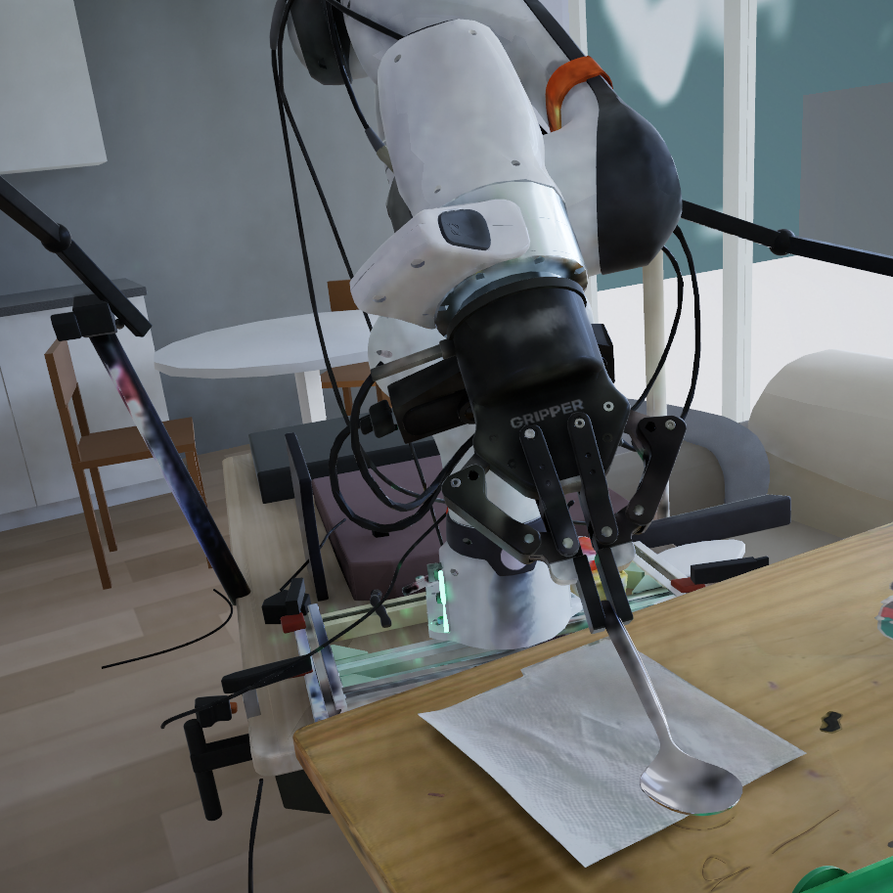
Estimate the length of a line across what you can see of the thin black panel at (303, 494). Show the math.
True span ≈ 24.4 cm
Edges: (293, 432), (321, 600)
Apparent span = √((321 - 293)² + (600 - 432)²) = 170 px
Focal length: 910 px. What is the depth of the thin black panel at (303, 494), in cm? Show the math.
Distance = focal length × true span / apparent span = 910 × 24.4 / 170 = 130.6 cm
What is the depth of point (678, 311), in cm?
72.2
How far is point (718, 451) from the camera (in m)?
2.303
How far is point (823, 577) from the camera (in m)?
0.655
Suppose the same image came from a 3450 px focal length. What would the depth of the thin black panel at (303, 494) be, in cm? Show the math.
Distance = focal length × true span / apparent span = 3450 × 24.4 / 170 = 495.2 cm
